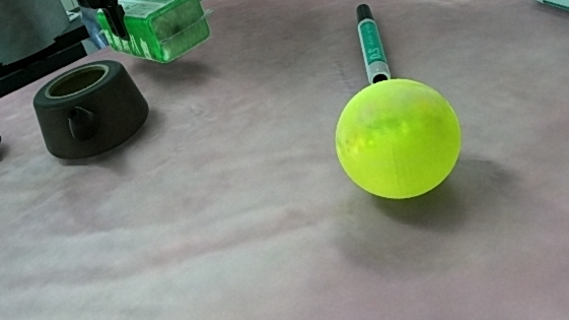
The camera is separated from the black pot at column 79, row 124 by 0.450 m.
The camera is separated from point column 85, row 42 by 1.056 m.
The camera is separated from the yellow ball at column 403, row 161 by 0.313 m.
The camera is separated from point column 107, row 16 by 0.572 m.
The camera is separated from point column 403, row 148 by 0.311 m.
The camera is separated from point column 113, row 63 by 0.511 m.
